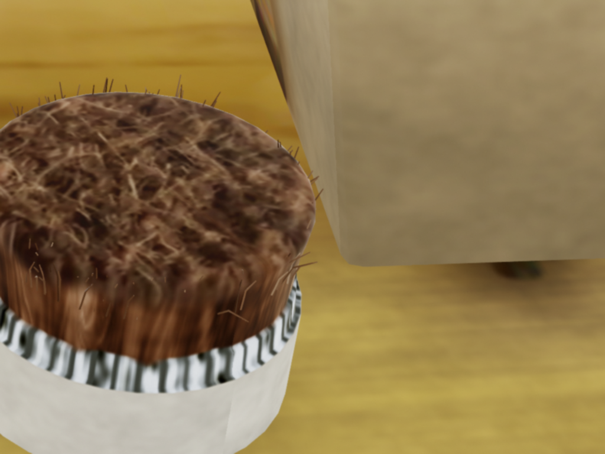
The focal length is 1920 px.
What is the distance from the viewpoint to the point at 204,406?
477mm

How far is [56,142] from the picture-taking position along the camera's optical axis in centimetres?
49.0

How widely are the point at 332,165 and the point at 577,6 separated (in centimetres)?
8.5

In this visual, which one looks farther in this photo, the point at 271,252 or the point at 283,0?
the point at 283,0

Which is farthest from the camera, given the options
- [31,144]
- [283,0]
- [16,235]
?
[283,0]

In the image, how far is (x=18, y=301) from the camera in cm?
46.9

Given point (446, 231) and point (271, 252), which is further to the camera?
point (446, 231)

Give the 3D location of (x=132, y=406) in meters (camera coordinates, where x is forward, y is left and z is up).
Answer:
(0.470, 0.042, -0.044)

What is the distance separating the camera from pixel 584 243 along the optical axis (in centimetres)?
58.8

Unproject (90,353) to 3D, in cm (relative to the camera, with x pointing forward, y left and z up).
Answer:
(46.6, 5.1, -3.1)

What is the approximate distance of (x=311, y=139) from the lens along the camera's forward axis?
0.600 m

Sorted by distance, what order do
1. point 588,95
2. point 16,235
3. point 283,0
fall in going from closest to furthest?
point 16,235, point 588,95, point 283,0

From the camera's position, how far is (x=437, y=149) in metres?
0.554

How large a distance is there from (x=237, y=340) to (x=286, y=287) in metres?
0.019

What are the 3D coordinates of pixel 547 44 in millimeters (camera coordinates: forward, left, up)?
(542, -69, 51)

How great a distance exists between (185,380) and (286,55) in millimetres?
182

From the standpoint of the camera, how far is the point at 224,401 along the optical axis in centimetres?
48.0

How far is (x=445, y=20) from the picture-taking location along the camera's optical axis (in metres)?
0.529

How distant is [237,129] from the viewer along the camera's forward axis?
20.03 inches

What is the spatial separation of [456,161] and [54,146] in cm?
12.9

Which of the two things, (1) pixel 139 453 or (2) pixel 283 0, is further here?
(2) pixel 283 0

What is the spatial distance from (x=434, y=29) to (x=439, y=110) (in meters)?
0.027

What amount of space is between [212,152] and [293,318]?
1.90 inches
